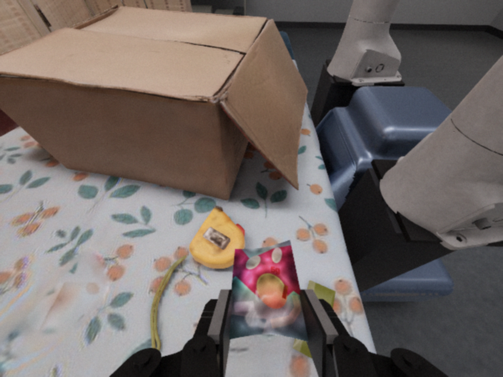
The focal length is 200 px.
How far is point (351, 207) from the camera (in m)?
0.460
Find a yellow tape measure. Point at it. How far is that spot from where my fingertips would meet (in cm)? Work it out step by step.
Where the fingertips would meet: pixel (266, 310), depth ≈ 11.4 cm
Yellow tape measure: pixel (212, 236), depth ≈ 26.5 cm
Ahead = object depth − fingertip depth = 26.5 − 11.4 = 15.1 cm
Right of the fingertips ≈ -6.0 cm
Down from the fingertips ≈ -0.6 cm
Total distance = √(ahead² + right² + down²) = √(15.1² + (-6.0)² + (-0.6)²) = 16.3 cm
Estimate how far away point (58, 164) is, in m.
0.391
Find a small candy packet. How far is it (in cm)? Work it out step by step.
Pixel: (261, 272)
Edge pixels: (268, 334), (271, 245)
Span in the image = √((271 − 268)² + (334 − 245)²) = 89 px
Real span ≈ 5.5 cm
Distance from the camera = focal length × real span ÷ span in the image = 200 × 5.5 ÷ 89 = 12.4 cm
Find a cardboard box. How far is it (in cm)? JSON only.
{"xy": [152, 127], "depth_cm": 25.0}
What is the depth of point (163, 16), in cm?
40.5
